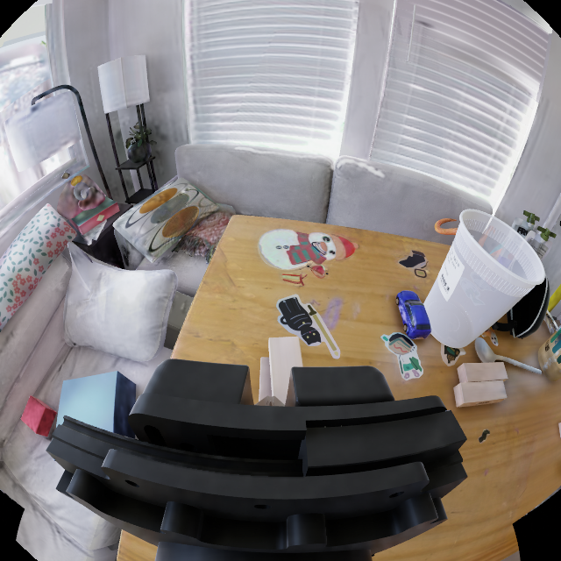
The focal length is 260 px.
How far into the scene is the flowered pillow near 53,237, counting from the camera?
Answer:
29.5 inches
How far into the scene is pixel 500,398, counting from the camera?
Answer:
7.6 inches
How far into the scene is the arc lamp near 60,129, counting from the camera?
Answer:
25.1 inches
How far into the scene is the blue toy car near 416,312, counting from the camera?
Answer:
10.6 inches
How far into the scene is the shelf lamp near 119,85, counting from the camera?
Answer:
36.7 inches
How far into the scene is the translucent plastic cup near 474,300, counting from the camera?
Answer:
7.9 inches
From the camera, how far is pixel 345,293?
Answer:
12.5 inches
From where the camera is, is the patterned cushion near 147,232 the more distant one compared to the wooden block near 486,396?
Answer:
Yes
